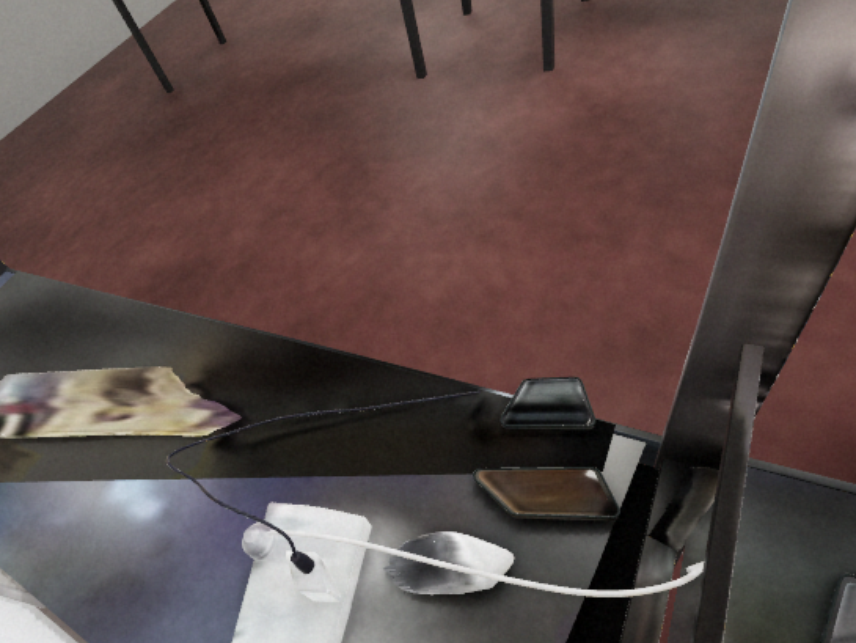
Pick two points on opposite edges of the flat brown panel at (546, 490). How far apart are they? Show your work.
True size ≈ 5.0 cm
Edge pixels: (545, 518), (547, 467)
Size in pixels = √((547 - 545)² + (518 - 467)²) = 51 px
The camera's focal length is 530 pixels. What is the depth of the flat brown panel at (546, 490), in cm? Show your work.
Distance = focal length · true size / size in pixels = 530 · 5.0 / 51 = 52.0 cm
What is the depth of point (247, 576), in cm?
56.5
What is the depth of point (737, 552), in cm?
44.5
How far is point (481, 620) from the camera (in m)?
0.473
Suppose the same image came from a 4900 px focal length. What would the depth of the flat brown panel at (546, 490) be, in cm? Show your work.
Distance = focal length · true size / size in pixels = 4900 · 5.0 / 51 = 480.4 cm
